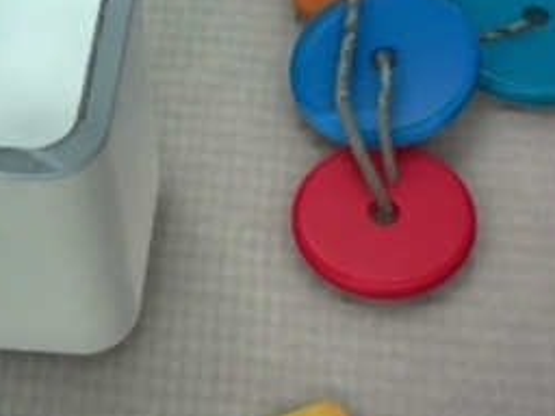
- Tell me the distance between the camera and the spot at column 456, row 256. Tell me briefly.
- Roughly 0.63 m.
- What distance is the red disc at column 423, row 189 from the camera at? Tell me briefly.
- The depth is 0.66 m.
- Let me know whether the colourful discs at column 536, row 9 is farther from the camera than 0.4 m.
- yep
